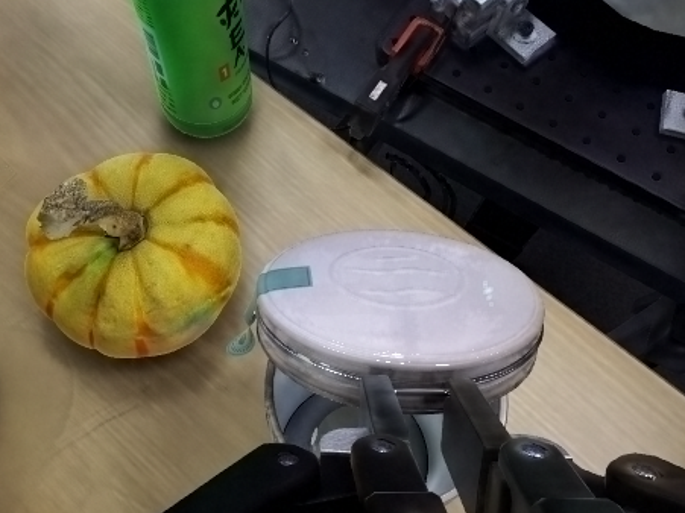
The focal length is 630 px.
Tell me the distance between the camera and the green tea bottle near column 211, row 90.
approx. 0.407 m
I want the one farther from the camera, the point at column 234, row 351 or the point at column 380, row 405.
the point at column 234, row 351
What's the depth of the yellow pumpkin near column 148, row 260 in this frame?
approx. 0.345 m
